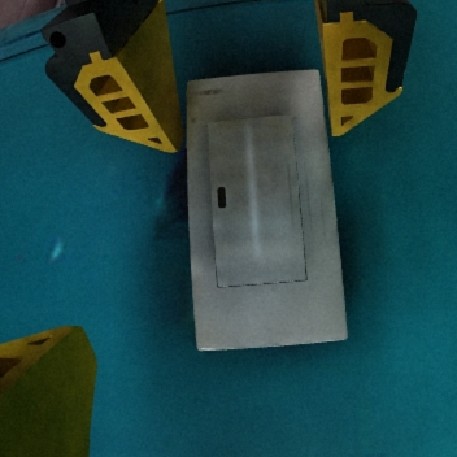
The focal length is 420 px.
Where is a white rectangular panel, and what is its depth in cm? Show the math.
Position in the image: (277, 122)
Opposite edges: (188, 216), (334, 204)
Size in the image = √((334 − 188)² + (216 − 204)²) = 146 px
Real size ≈ 5.9 cm
Depth = focal length × real size / size in the image = 420 × 5.9 / 146 = 17.0 cm
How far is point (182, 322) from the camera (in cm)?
18.7
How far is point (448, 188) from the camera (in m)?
0.183
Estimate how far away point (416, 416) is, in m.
0.169
